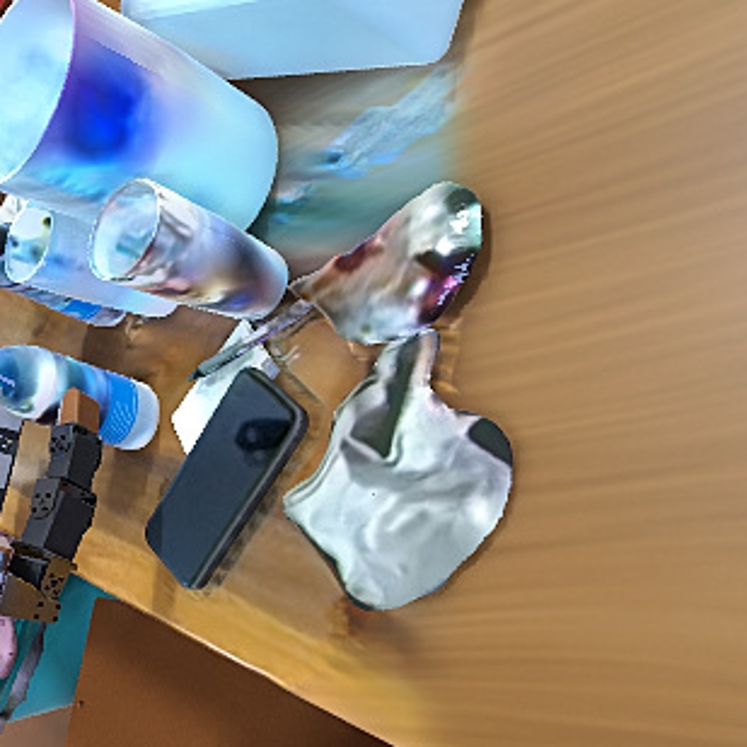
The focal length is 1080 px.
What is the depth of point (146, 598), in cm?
87.2
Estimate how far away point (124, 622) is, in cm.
159.2
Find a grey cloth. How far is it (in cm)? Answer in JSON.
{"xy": [390, 506], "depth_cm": 68.3}
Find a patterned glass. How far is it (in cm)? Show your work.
Location: (201, 271)
Edge pixels: (97, 215), (275, 304)
Span in pixels = √((275 - 97)² + (304 - 215)²) = 199 px
Real span ≈ 14.6 cm
Depth = focal length × real span / span in pixels = 1080 × 14.6 / 199 = 79.2 cm
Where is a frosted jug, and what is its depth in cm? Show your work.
Location: (160, 117)
Edge pixels: (77, 219), (166, 41)
Span in pixels = √((166 - 77)² + (219 - 41)²) = 199 px
Real span ≈ 14.2 cm
Depth = focal length × real span / span in pixels = 1080 × 14.2 / 199 = 77.1 cm
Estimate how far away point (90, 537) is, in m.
0.948
